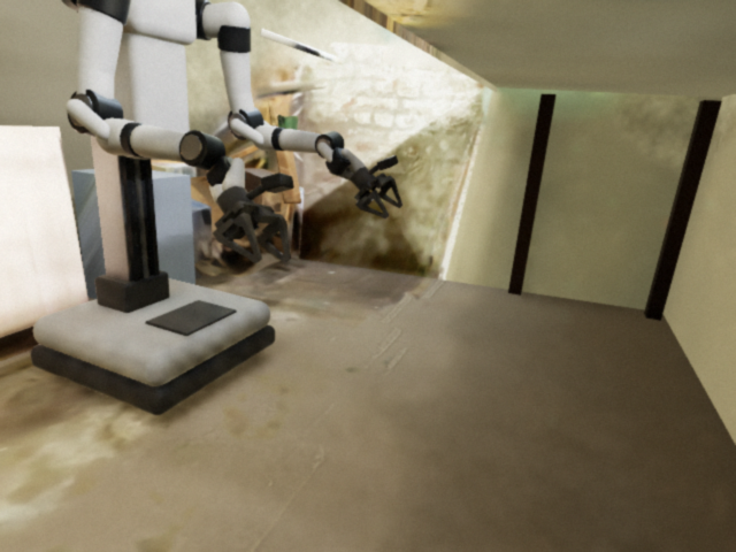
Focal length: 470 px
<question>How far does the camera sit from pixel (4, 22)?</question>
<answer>1810 millimetres.</answer>
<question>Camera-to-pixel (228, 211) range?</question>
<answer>784 millimetres.</answer>
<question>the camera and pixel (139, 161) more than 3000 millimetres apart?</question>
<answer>No.</answer>
